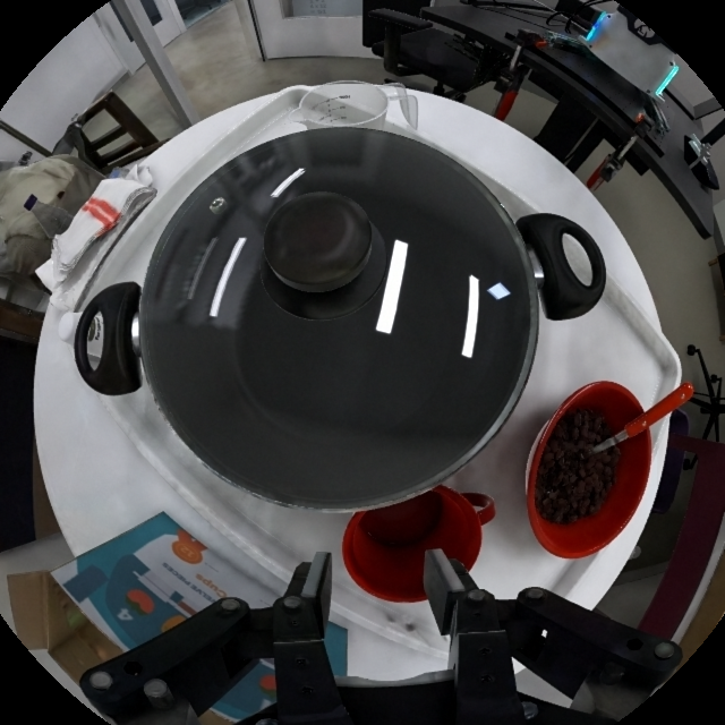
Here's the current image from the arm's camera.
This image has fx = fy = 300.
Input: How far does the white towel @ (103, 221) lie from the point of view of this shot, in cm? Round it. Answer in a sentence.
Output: The distance from the camera to the white towel @ (103, 221) is 24 cm.
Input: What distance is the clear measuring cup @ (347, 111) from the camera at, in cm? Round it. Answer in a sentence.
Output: The depth of the clear measuring cup @ (347, 111) is 25 cm.
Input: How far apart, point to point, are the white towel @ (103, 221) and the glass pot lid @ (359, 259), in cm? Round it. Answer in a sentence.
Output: The glass pot lid @ (359, 259) lies at a distance from the white towel @ (103, 221) of about 35 cm.
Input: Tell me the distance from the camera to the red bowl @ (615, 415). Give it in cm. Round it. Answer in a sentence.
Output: In camera coordinates, the red bowl @ (615, 415) has a depth of 23 cm.
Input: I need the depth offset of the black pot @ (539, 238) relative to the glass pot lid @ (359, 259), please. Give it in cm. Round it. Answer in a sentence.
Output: From the camera, the black pot @ (539, 238) is more distant than the glass pot lid @ (359, 259) by 6 cm.
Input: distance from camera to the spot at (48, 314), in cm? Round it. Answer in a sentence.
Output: Relative to the camera, the spot at (48, 314) sits at a depth of 27 cm.
